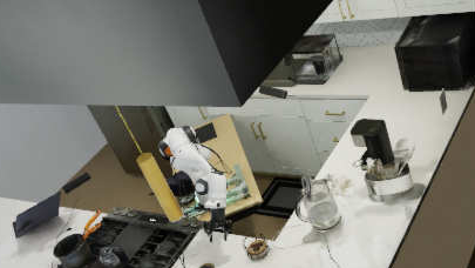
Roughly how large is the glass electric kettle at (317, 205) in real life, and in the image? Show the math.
Physical size ~ 24.8 cm
Endpoints: (313, 226), (324, 180)
Size in pixels = sqrt((324 - 313)**2 + (226 - 180)**2) = 47 px
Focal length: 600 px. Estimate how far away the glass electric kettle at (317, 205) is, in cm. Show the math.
Depth = focal length * physical size / size in pixels = 600 * 24.8 / 47 = 316.6 cm
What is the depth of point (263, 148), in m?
4.821
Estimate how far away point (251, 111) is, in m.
4.600
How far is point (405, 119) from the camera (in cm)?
354.3
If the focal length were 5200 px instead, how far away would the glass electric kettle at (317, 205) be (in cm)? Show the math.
Depth = focal length * physical size / size in pixels = 5200 * 24.8 / 47 = 2743.8 cm
